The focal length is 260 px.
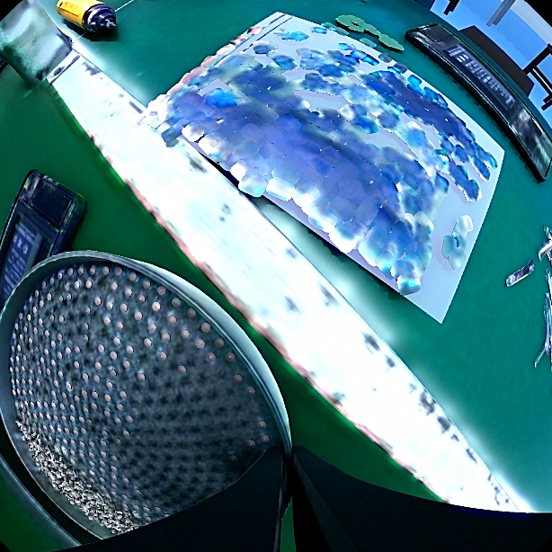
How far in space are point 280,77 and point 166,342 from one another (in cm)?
14.6

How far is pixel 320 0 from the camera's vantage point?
0.432 ft

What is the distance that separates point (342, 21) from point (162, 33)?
141 millimetres

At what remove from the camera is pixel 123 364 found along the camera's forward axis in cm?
6.2

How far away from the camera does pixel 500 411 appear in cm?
11.0

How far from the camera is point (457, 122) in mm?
119

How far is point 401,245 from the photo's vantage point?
0.356ft

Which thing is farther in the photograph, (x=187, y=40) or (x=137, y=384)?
(x=187, y=40)

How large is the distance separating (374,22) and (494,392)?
0.945 ft

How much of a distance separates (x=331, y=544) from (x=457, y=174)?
0.163 metres

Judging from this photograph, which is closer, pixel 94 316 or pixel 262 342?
pixel 94 316

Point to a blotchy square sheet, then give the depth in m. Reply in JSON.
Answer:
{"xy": [361, 116], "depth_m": 0.118}

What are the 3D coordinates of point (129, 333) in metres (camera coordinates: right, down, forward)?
(-0.041, 0.016, 0.063)

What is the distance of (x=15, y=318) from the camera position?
0.205 ft

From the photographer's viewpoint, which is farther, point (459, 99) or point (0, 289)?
point (459, 99)

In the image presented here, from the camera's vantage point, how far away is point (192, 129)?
0.111m

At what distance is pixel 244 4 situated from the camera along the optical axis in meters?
0.131

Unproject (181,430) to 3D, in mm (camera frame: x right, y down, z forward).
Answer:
(-27, 44, 62)
